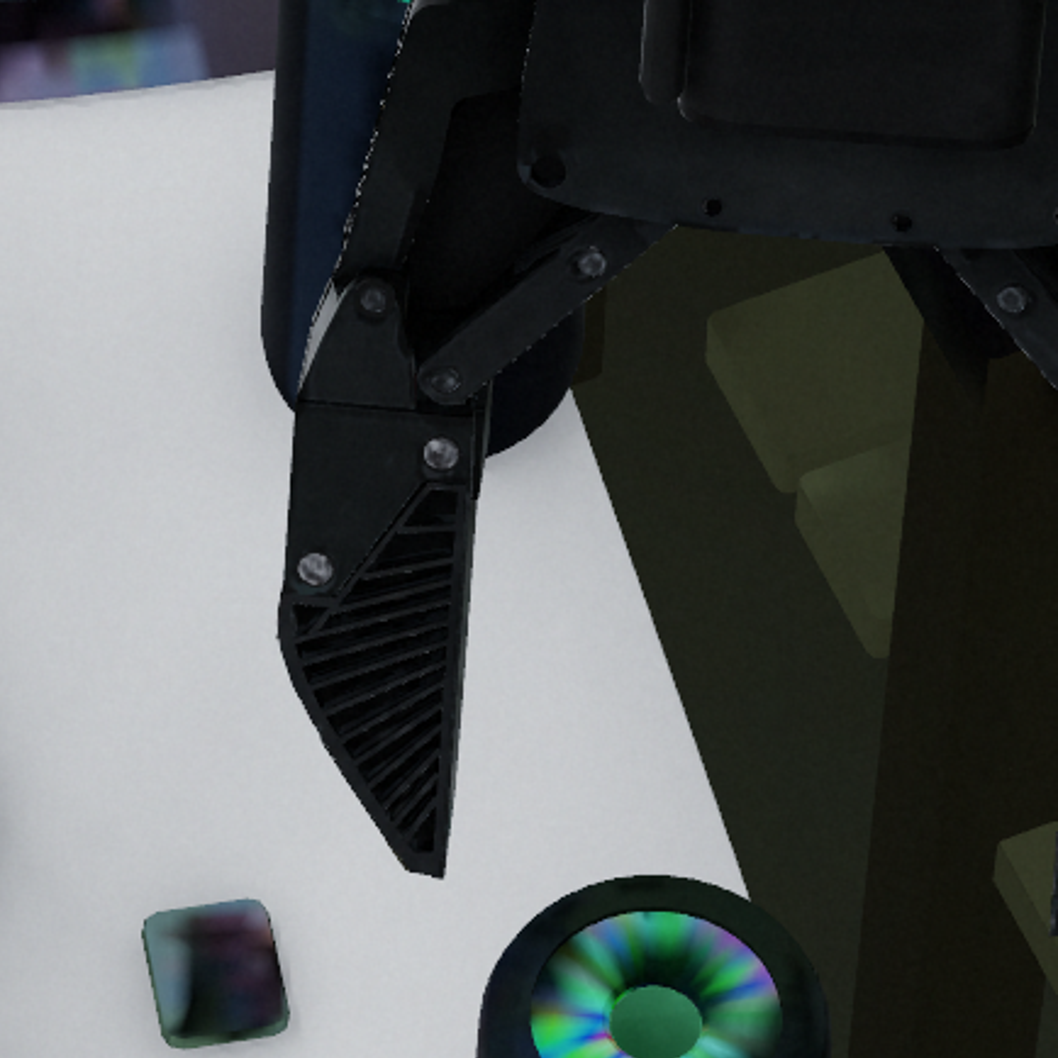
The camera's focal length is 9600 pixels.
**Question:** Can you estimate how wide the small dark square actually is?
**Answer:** 0.02 m.

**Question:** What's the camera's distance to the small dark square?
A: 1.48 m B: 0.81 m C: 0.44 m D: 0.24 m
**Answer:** A

